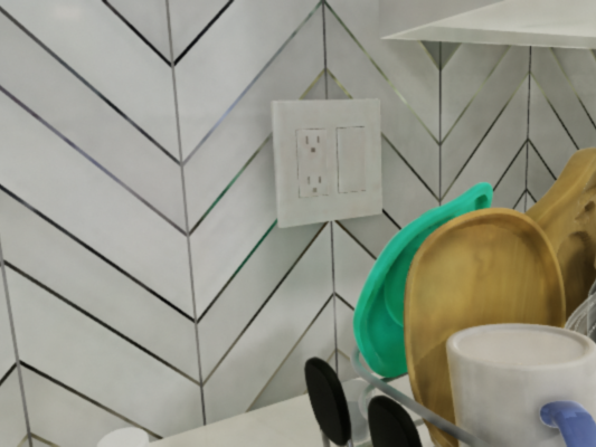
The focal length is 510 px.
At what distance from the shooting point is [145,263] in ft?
1.484

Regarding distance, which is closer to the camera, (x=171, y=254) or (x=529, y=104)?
(x=171, y=254)

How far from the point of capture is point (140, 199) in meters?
0.443

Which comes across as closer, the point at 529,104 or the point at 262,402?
the point at 262,402

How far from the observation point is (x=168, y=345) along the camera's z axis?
0.472m

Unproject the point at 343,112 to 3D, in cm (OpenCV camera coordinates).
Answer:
(4.7, -11.3, 51.6)

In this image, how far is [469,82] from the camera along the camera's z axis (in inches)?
23.39

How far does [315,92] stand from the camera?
0.505 m

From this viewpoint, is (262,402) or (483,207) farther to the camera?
(262,402)

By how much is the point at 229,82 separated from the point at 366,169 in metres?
0.169

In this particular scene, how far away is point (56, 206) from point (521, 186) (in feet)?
1.795

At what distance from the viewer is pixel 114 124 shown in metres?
0.425

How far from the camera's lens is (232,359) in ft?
1.653

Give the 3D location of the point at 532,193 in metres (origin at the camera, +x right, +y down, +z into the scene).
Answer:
(0.312, -0.040, 0.671)

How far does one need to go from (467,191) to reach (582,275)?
0.157 metres

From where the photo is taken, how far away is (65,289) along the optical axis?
0.425 meters

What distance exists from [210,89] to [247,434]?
0.322 meters
